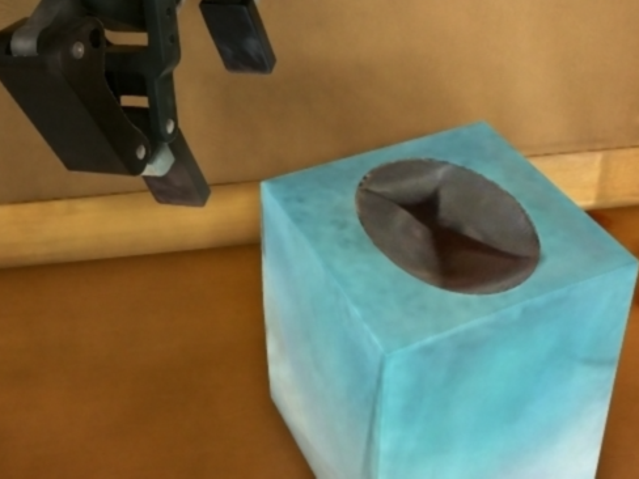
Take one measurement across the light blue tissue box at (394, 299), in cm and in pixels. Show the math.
Actual size ~ 15.6 cm
Opposite edges: (263, 299), (632, 299)
Apparent size = 632 - 263 = 369 px
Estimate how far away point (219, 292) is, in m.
0.56
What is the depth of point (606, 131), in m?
0.60
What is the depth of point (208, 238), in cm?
58.3
